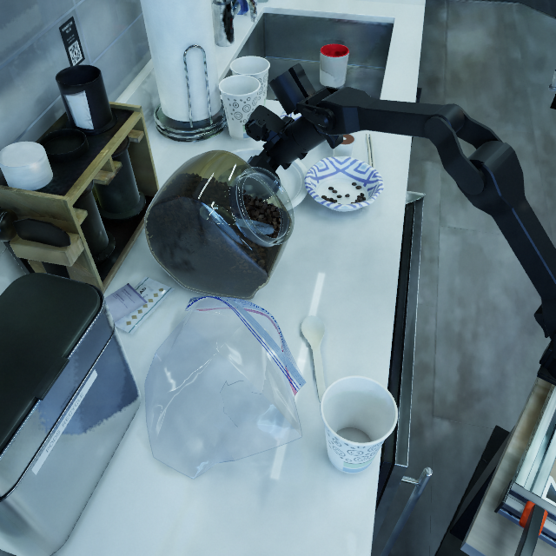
How far from the paper towel holder at [210, 122] is the glass container at [215, 237]?
(A) 11.2 centimetres
(B) 18.4 centimetres
(C) 49.1 centimetres
(D) 30.0 centimetres
(C)

How far from the clear zip bag at [229, 393] is the patterned paper bowl at [361, 174]?
(A) 151.7 centimetres
(B) 93.7 centimetres
(C) 57.9 centimetres
(D) 245.7 centimetres
(C)

How far from the paper cup at [368, 423] is the spot at [244, 137]?
(A) 23.1 centimetres
(B) 72.4 centimetres
(C) 49.5 centimetres
(D) 33.8 centimetres
(B)

How far from the black holder at [88, 93] is the spot at [53, 398]?
(A) 155.4 centimetres
(B) 49.1 centimetres
(C) 105.8 centimetres
(D) 72.1 centimetres
(B)

How far from the spot at [379, 434] is the spot at [491, 150]?
(A) 94.9 centimetres
(B) 61.6 centimetres
(C) 40.0 centimetres
(C)

How far from the spot at [292, 49] is the spot at [479, 400]?
(A) 130.3 centimetres
(B) 215.6 centimetres
(A)

Please identify which of the black holder at [88, 93] and the clear zip bag at [229, 393] is nearest the camera.
(A) the clear zip bag
(B) the black holder
(A)

The glass container at [215, 237] and the patterned paper bowl at [361, 174]: which is further from the camera?
(A) the patterned paper bowl
(B) the glass container
(A)

